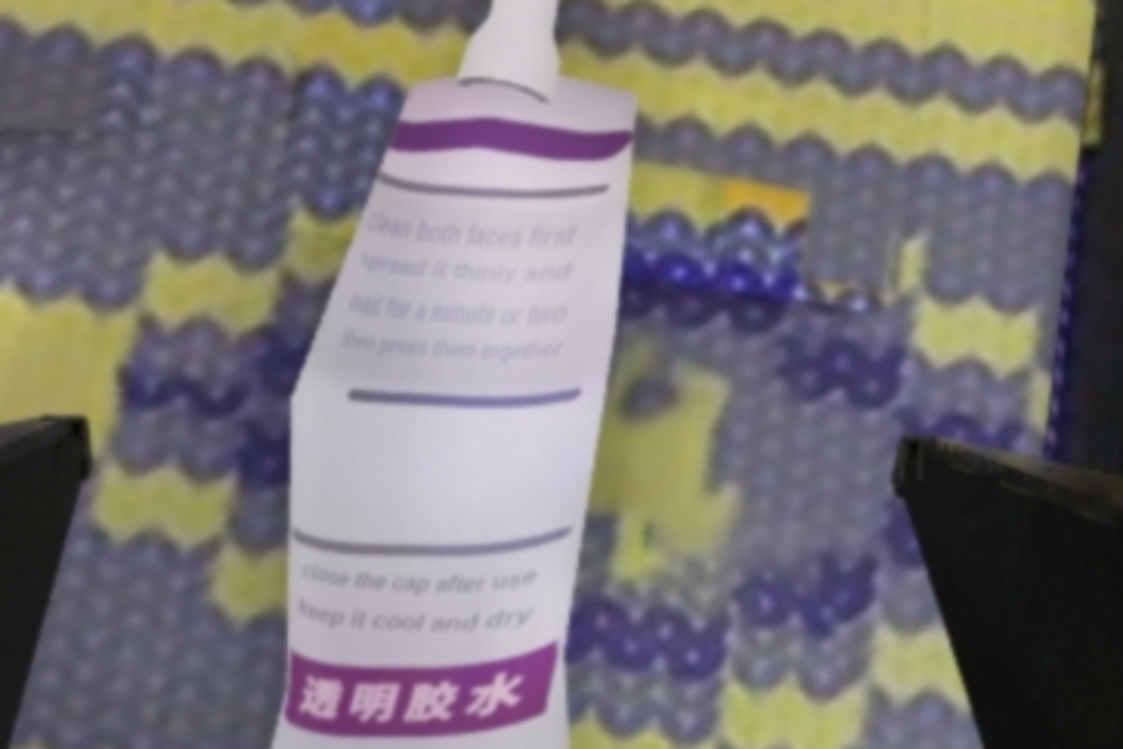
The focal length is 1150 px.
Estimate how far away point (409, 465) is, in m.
0.160
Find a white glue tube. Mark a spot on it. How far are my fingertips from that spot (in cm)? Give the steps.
Where the fingertips would meet: at (502, 449), depth ~ 10.2 cm
White glue tube: at (425, 589), depth ~ 15.8 cm
Forward = object depth - fingertip depth = 15.8 - 10.2 = 5.6 cm
Right of the fingertips ~ -1.1 cm
Down from the fingertips ~ 2.8 cm
Straight-line distance = sqrt(forward**2 + right**2 + down**2) = sqrt(5.6**2 + (-1.1)**2 + 2.8**2) = 6.4 cm
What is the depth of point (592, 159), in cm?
16.9
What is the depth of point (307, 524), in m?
0.160
